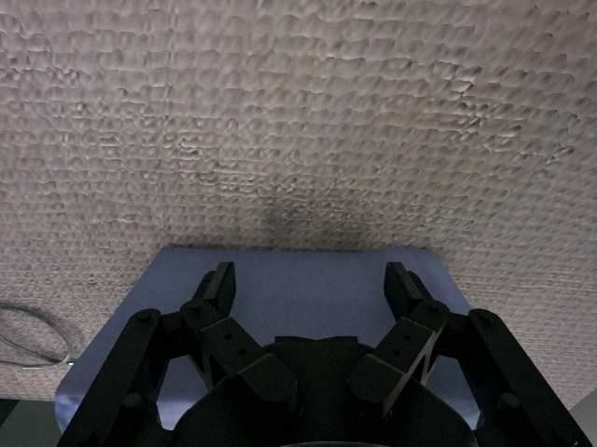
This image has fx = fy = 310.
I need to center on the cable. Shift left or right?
Left.

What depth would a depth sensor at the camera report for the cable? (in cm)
Approx. 29.0 centimetres.

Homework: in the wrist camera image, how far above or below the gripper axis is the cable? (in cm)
13.7 centimetres down.

